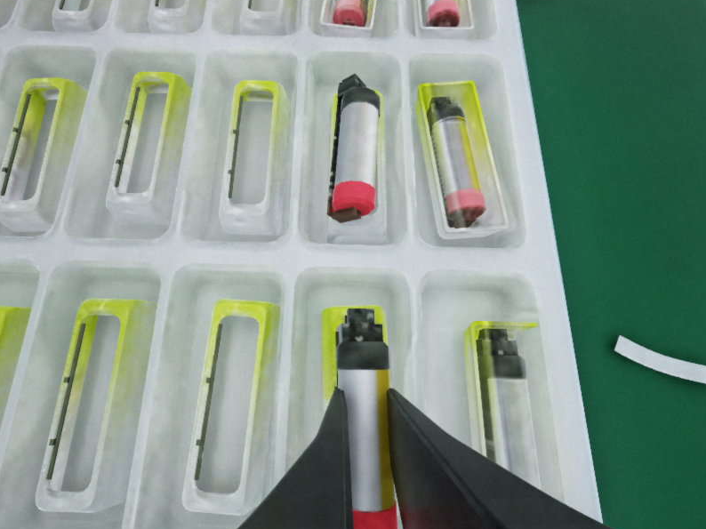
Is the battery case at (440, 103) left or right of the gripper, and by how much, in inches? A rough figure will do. Looks like 2in right.
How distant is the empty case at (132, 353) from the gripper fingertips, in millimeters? About 91mm.
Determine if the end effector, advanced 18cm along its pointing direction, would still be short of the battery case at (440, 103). No.
